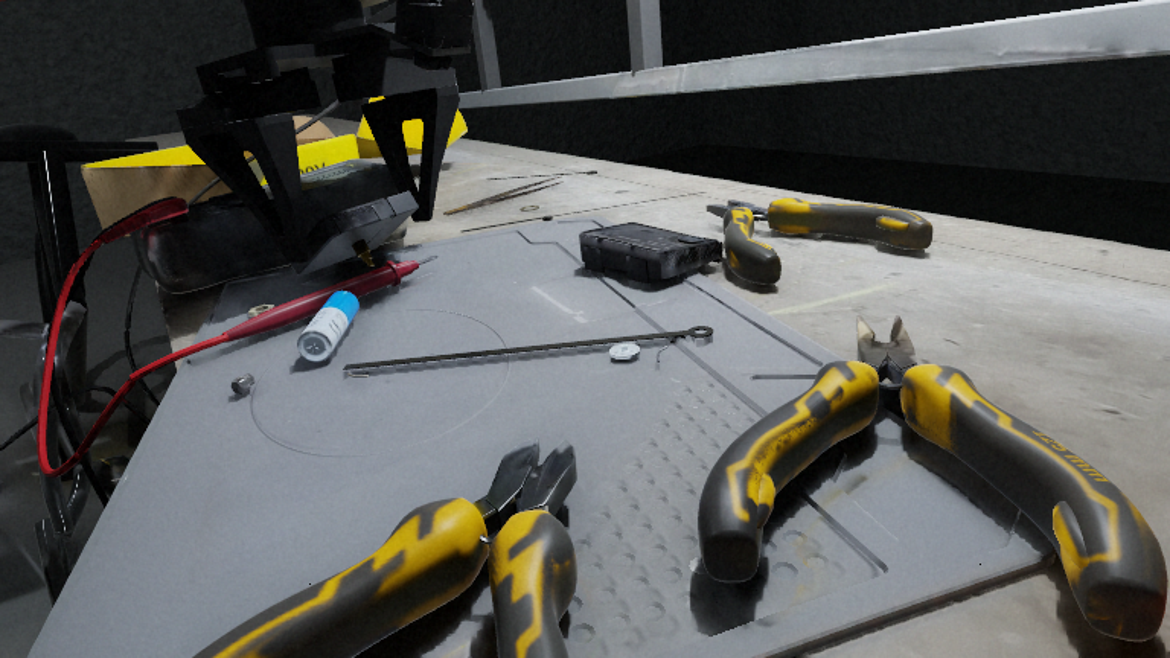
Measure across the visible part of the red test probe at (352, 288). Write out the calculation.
Real span ≈ 11.4 cm
Endpoints: (227, 340), (436, 255)
Span in the image = √((436 − 227)² + (340 − 255)²) = 226 px
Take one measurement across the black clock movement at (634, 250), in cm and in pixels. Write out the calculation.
Real span ≈ 6.2 cm
Endpoints: (579, 239), (700, 265)
Span in the image = √((700 − 579)² + (265 − 239)²) = 124 px
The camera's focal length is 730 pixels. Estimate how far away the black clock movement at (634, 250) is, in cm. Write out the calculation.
Distance from the camera = focal length × real span ÷ span in the image = 730 × 6.2 ÷ 124 = 36.5 cm
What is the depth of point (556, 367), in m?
0.266
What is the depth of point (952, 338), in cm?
25.8
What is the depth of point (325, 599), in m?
0.136
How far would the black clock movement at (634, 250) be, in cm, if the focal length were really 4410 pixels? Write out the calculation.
Distance from the camera = focal length × real span ÷ span in the image = 4410 × 6.2 ÷ 124 = 220.5 cm
